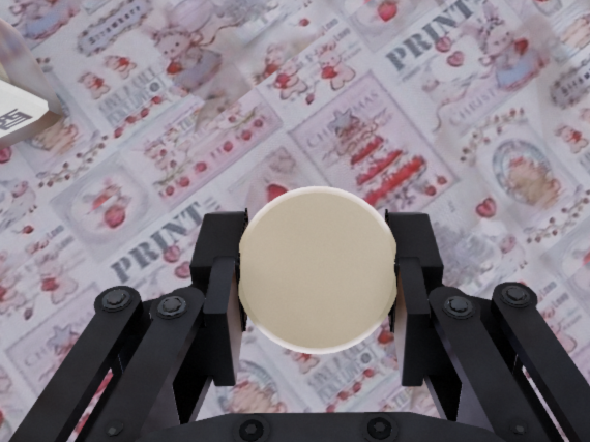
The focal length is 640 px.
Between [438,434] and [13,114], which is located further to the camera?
[13,114]

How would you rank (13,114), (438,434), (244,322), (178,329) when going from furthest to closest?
(13,114), (244,322), (178,329), (438,434)

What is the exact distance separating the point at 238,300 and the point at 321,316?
0.02m

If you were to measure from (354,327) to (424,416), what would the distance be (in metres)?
0.03

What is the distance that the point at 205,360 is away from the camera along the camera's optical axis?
11.4 centimetres

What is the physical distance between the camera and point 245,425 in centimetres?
8.6

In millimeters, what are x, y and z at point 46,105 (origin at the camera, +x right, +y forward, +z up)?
(-122, 316, 57)

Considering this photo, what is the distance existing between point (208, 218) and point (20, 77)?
209 mm

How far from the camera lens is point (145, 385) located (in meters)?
0.10

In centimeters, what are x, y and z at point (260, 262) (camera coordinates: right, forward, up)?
(-0.6, 11.9, -0.7)

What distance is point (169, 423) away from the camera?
102mm

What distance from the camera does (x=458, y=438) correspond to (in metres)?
0.08

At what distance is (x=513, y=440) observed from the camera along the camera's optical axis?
88 mm

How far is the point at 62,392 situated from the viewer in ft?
0.31

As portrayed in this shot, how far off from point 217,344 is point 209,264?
0.047 ft

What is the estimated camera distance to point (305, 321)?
11.8cm

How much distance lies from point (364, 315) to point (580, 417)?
4.0 centimetres

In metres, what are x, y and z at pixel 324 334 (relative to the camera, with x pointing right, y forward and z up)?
(0.005, 0.118, -0.020)

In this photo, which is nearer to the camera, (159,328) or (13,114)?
(159,328)

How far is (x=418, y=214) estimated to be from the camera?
0.420ft

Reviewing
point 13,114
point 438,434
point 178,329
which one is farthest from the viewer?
point 13,114

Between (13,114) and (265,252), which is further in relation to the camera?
(13,114)

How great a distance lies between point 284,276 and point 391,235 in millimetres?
21
